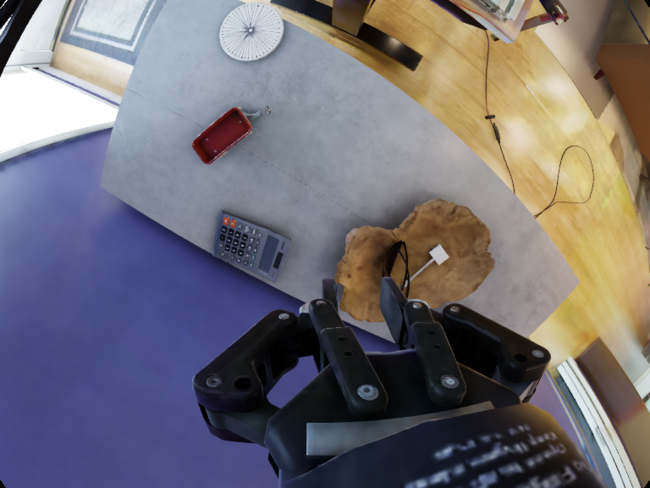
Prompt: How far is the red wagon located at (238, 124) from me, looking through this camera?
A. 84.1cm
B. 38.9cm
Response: B

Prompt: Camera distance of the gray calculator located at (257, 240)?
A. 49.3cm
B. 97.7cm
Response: A

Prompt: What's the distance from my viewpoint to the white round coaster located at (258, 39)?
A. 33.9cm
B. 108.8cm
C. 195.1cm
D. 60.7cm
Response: A

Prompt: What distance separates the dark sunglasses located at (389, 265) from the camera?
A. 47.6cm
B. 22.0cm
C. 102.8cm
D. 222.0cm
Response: A

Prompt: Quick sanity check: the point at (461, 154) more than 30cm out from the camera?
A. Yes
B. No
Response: A

